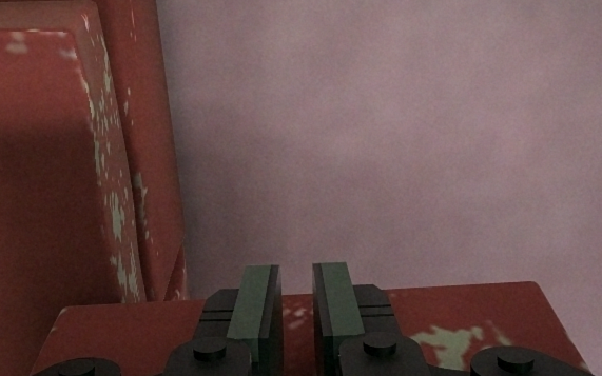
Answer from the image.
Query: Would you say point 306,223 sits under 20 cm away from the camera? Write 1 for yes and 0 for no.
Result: 0
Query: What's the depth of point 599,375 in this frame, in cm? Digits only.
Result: 35.5
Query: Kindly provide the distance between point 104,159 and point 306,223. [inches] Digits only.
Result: 5.1
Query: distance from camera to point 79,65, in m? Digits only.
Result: 0.180
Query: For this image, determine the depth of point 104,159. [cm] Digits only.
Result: 20.4
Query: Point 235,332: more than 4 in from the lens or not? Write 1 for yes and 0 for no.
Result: 1
